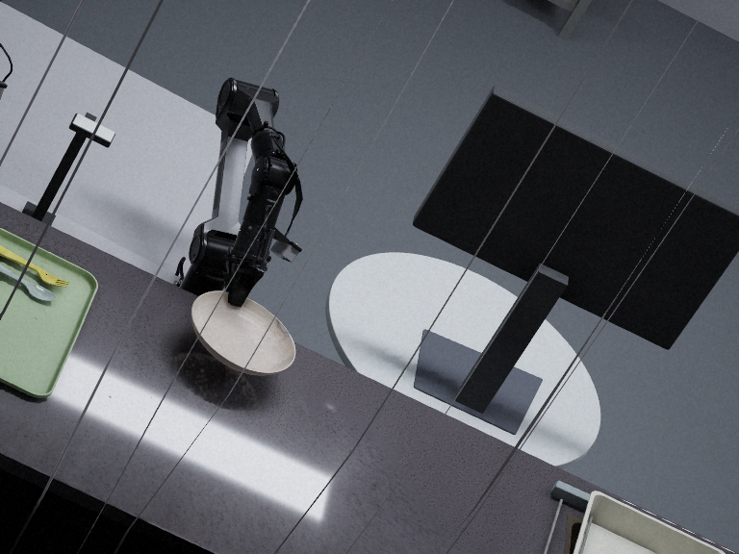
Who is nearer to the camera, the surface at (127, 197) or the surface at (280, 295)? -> the surface at (127, 197)
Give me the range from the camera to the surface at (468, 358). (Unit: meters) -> around 5.07 meters
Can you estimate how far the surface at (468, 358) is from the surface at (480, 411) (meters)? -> around 0.16 meters
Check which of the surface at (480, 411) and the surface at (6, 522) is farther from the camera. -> the surface at (480, 411)
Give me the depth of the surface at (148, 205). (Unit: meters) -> around 4.90 meters
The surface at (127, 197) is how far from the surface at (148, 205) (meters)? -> around 0.04 meters
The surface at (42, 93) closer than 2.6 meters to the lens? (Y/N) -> N
